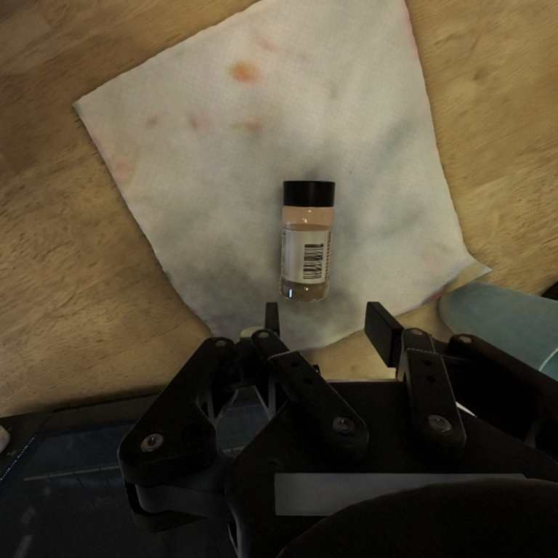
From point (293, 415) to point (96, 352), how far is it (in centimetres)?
30.7

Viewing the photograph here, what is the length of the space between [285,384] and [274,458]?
0.023 meters

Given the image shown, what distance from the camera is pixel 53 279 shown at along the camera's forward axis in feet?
0.906

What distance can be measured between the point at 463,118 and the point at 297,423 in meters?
0.293

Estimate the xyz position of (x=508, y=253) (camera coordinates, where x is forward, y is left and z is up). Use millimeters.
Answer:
(283, -237, 27)

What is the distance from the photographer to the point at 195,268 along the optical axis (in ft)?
0.865

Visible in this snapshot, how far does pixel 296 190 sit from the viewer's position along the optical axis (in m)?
0.215

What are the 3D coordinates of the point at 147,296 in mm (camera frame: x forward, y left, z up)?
(285, 138, -19)

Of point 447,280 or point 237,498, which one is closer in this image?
point 237,498

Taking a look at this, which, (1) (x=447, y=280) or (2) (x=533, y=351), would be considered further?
(1) (x=447, y=280)

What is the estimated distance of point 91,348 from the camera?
302 millimetres

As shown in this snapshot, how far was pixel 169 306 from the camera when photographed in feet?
0.950

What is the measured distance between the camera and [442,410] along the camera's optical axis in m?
0.075

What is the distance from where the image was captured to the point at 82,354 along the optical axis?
30.4 cm

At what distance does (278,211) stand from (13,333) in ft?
1.025

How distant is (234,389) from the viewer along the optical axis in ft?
0.385

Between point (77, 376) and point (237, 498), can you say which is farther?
point (77, 376)
